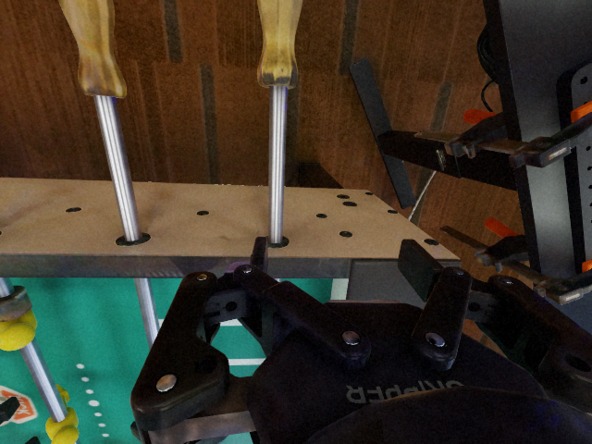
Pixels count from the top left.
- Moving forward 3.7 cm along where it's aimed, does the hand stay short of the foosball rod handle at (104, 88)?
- yes
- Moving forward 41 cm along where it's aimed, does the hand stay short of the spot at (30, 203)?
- no
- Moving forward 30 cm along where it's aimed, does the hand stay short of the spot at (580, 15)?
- no
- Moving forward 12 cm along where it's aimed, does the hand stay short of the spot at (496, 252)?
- yes
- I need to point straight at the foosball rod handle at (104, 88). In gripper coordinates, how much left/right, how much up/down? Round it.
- left 18 cm and up 10 cm
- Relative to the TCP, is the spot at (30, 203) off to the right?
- no
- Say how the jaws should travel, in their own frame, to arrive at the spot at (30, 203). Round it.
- left 39 cm, down 3 cm and forward 19 cm
